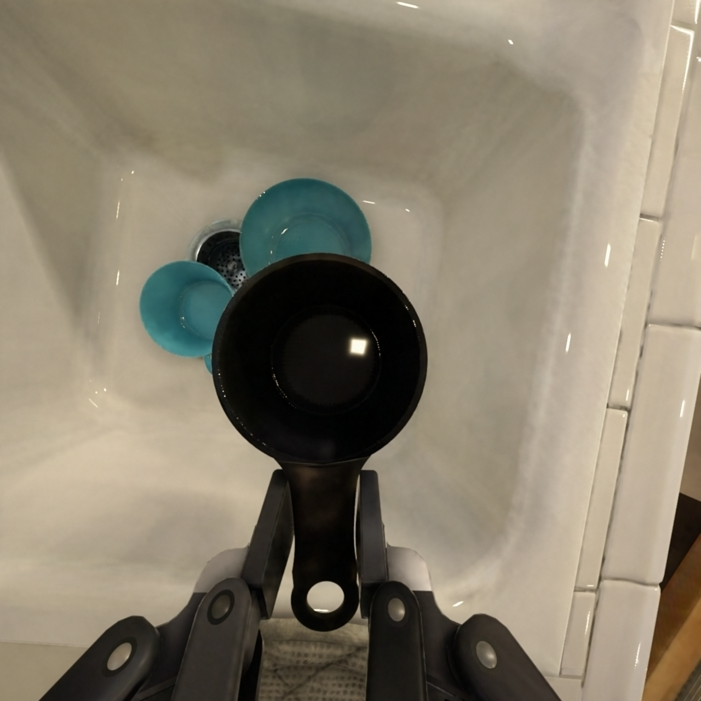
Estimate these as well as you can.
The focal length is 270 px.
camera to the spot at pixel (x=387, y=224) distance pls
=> 34.0 cm
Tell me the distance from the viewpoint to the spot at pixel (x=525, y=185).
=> 19.7 cm
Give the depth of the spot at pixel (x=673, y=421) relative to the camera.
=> 15.7 cm
